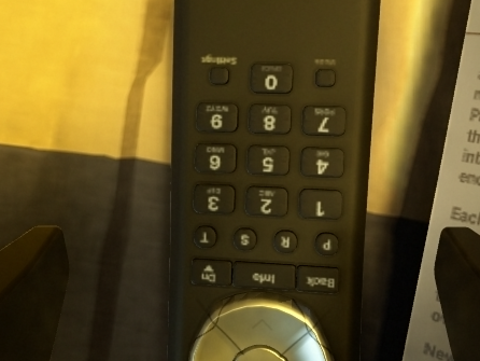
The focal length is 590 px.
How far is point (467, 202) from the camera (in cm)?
12.6
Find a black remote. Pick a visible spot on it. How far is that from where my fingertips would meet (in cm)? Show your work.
Where the fingertips would meet: at (251, 252), depth ≈ 10.1 cm
Black remote: at (263, 61), depth ≈ 14.0 cm
Forward = object depth − fingertip depth = 14.0 − 10.1 = 3.9 cm
Right of the fingertips ≈ 0.3 cm
Down from the fingertips ≈ -3.9 cm
Distance = √(forward² + right² + down²) = √(3.9² + 0.3² + (-3.9)²) = 5.5 cm
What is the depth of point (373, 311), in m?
0.156
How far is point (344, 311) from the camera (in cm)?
13.8
